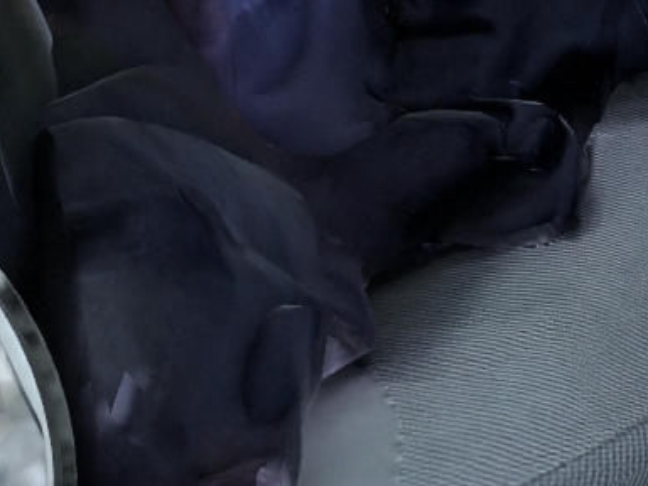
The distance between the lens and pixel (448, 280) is 0.825 m.
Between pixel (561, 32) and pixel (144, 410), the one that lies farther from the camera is pixel (561, 32).
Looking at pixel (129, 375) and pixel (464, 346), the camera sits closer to pixel (129, 375).
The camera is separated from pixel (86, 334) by 0.687 m.
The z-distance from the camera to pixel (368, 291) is 0.823 m.
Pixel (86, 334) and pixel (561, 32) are 0.298 m apart.
